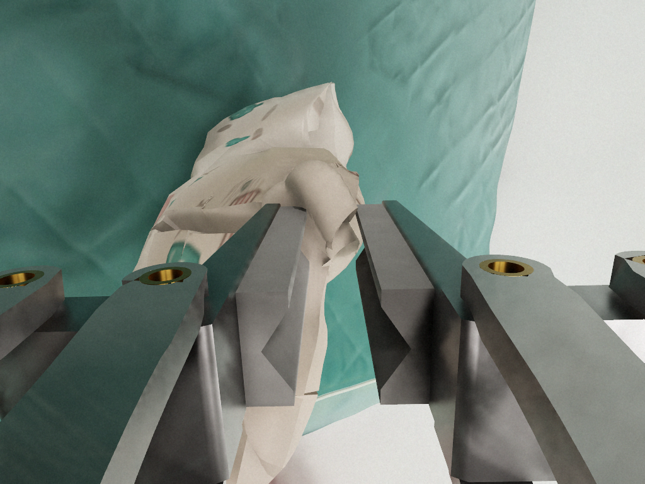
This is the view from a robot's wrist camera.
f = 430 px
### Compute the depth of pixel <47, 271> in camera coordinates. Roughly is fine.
Pixel <47, 271> lies at roughly 5 centimeters from the camera.

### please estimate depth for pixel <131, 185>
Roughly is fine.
The z-distance from the camera to pixel <131, 185> is 23 centimeters.

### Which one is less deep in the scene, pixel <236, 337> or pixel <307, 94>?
Between pixel <236, 337> and pixel <307, 94>, the one that comes first in depth is pixel <236, 337>.

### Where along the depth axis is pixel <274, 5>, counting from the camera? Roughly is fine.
Relative to the camera, pixel <274, 5> sits at a depth of 27 centimeters.

